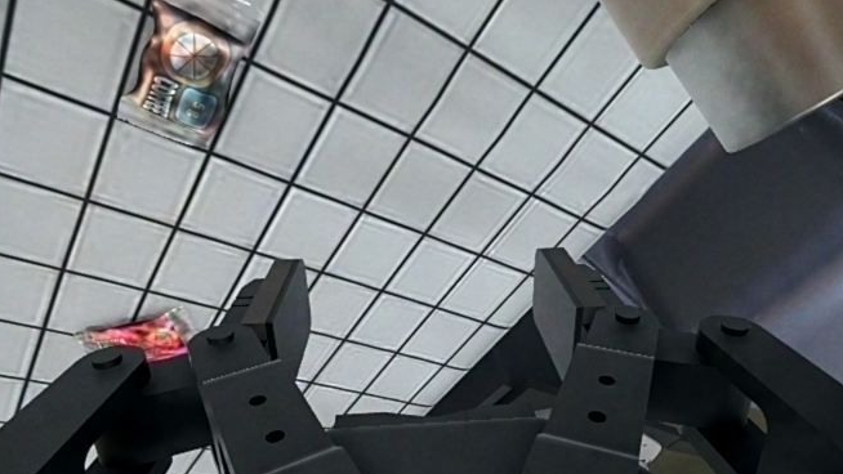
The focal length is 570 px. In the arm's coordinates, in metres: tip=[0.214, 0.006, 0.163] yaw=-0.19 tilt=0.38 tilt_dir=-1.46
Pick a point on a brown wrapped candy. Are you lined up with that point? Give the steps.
Brown wrapped candy: at (170, 92)
Where the gripper would land: (374, 76)
Error right in the picture ≈ -0.080 m
Error up in the picture ≈ 0.003 m
Picture right, in the arm's axes = (cos(yaw), sin(yaw)) = (cos(-0.19), sin(-0.19)) = (0.982, -0.189)
Picture up, in the arm's axes = (-sin(yaw), cos(yaw)) = (0.189, 0.982)
Move = error right * picture right + error up * picture up = -0.080 * (0.982, -0.189) + 0.003 * (0.189, 0.982) = (-0.078, 0.018) m
New position = tip + move = (0.214, 0.006) + (-0.078, 0.018) = (0.136, 0.024) m
Distance to move = sqrt((-0.078)^2 + 0.018^2) = 0.080 m
Lined up (within 0.02 m)? 0.080 >= 0.02, so no
